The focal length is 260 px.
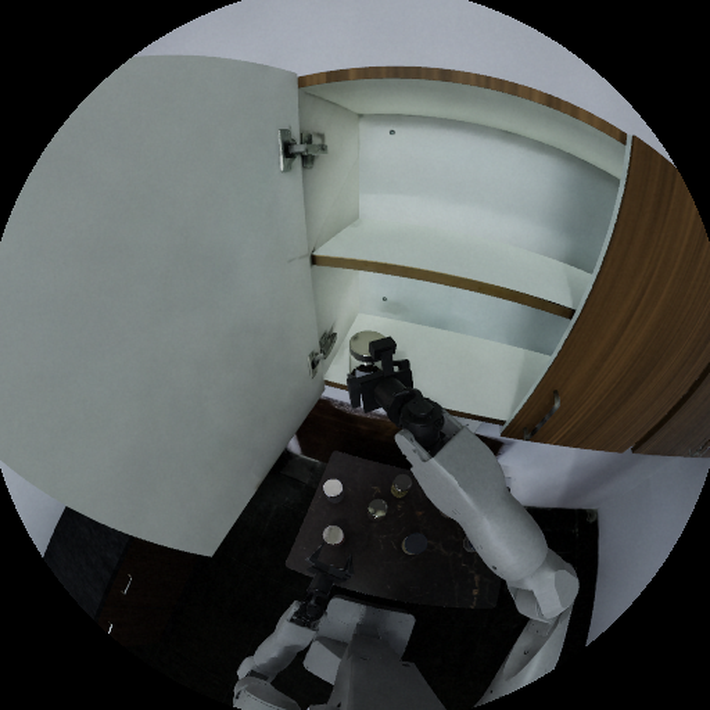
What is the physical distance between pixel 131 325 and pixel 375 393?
0.393 m

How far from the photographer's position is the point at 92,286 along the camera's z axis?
0.113 metres

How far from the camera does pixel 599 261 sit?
0.217m

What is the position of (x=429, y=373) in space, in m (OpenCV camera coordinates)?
(0.178, 0.045, 0.596)

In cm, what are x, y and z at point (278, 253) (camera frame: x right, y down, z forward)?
(-10.1, -13.4, 31.0)

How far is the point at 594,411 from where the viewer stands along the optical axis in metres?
0.360

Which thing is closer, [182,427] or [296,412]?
[182,427]

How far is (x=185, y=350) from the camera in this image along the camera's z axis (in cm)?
22.1

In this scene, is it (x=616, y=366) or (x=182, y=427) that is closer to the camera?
(x=182, y=427)

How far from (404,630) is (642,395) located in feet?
5.076

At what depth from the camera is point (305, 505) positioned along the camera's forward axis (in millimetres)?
1604

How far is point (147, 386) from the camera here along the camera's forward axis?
0.185m

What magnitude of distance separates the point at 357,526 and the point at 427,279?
3.294 ft

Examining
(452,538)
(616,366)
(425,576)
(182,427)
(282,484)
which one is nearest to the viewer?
(182,427)

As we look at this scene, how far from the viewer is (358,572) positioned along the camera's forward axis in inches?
30.08

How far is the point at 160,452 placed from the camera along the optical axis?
208mm

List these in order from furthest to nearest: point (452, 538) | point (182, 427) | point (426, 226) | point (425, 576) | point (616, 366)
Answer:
point (452, 538) → point (425, 576) → point (426, 226) → point (616, 366) → point (182, 427)

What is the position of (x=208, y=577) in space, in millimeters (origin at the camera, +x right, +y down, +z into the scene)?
(-1028, 1564, 1104)

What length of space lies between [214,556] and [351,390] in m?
1.861

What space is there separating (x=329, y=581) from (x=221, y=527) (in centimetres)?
38.7

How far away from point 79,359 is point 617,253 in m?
0.574

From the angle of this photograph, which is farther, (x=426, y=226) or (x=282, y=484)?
(x=282, y=484)

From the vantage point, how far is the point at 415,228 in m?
0.521
